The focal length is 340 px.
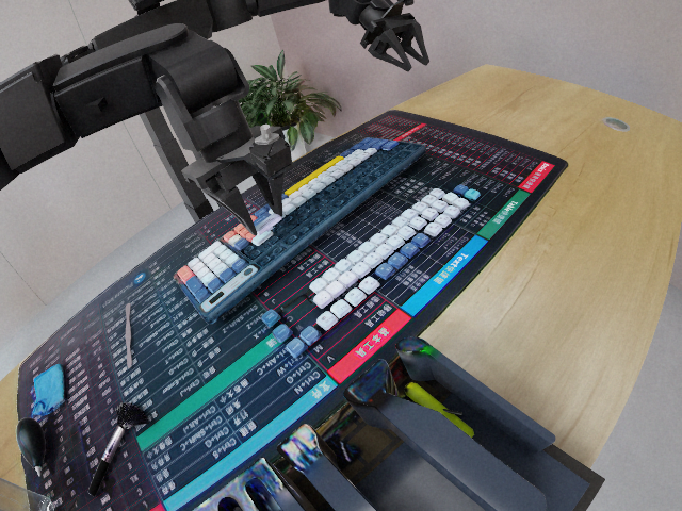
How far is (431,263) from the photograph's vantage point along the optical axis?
0.370 metres

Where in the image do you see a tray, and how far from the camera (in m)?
[475, 465], 0.155 m

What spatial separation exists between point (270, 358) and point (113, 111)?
12.05 inches

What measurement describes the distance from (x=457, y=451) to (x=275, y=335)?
21.5 cm

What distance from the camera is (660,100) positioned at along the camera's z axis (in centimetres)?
68.4

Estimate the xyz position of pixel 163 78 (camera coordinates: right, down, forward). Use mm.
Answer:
(-160, -160, 253)

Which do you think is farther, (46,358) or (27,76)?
(46,358)

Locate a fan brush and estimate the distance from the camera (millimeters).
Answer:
[135,418], 290 millimeters

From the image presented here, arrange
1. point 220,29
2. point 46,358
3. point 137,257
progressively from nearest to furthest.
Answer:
point 46,358, point 220,29, point 137,257

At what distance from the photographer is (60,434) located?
0.951 feet

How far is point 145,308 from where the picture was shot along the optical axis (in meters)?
0.420

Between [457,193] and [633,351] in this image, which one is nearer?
[633,351]

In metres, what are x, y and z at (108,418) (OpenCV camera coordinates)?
(-0.268, 0.188, 0.302)

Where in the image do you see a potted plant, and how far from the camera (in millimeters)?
[256, 117], 1993 millimeters

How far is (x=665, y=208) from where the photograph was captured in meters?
0.337

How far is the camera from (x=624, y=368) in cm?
22.7

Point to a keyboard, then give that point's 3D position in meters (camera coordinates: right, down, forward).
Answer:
[232,263], at (-0.131, 0.010, 0.402)

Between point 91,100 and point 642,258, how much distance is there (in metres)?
0.629

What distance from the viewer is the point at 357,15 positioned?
527 mm

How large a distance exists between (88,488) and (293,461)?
0.265 metres

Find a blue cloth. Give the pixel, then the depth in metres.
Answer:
[53, 393], 0.326 metres

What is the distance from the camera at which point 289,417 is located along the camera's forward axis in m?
0.278
